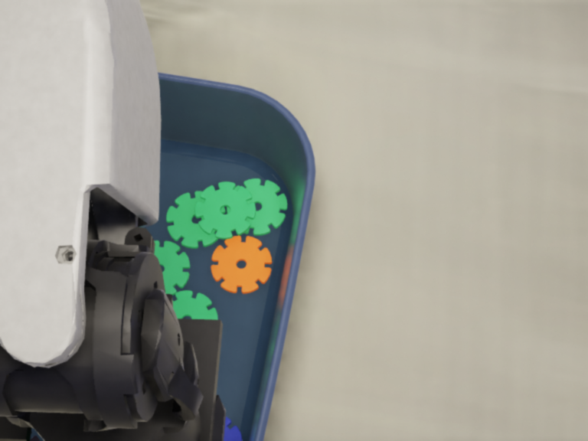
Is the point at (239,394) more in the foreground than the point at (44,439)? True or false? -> false
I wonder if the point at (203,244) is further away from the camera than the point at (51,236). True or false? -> true
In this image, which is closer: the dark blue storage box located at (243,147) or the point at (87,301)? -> The point at (87,301) sits closer.
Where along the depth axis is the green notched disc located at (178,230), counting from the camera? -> I'd say 1072mm.
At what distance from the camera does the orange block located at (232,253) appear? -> The depth is 1066mm.
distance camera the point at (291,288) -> 990mm.
